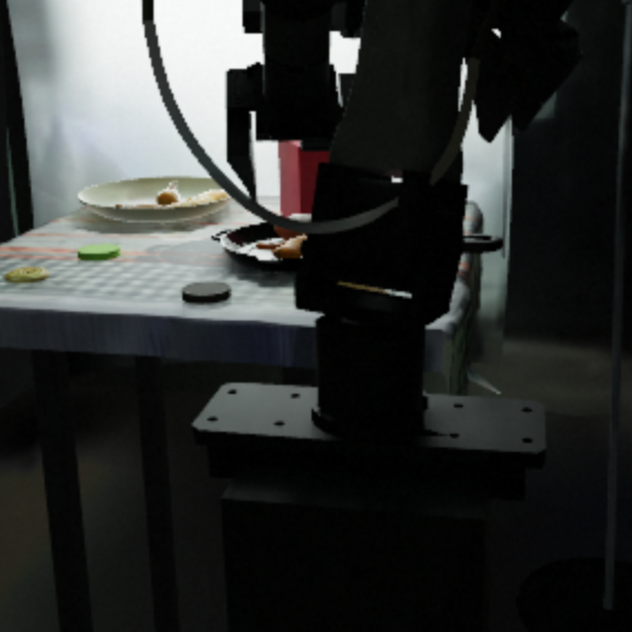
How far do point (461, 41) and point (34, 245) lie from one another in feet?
2.11

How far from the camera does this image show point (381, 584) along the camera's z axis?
0.53m

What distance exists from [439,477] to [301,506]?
0.262 feet

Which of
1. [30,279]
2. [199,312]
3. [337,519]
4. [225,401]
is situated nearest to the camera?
[337,519]

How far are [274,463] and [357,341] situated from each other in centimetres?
9.1

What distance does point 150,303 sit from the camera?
85.2cm

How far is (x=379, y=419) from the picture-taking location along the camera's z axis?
1.768ft

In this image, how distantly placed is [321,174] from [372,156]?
0.107 ft

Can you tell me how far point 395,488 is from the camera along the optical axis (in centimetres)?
53.3

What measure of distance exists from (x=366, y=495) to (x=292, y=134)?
1.268 feet

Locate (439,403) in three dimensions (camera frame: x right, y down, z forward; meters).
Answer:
(0.074, 0.052, 0.584)

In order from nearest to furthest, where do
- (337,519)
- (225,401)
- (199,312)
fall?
(337,519), (225,401), (199,312)

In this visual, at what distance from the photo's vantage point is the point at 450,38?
53.2cm

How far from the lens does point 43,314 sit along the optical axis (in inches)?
33.07

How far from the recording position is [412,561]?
0.52 meters

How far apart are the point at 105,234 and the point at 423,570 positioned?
68.1 centimetres

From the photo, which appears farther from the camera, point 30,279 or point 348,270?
point 30,279

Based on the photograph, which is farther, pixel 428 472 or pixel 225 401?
pixel 225 401

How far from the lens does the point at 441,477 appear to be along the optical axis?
542 mm

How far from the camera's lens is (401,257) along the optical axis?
51.6 centimetres

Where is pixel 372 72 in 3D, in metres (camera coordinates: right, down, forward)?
(0.032, -0.135, 0.527)

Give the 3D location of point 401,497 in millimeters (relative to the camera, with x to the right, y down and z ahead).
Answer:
(46, 96, 524)
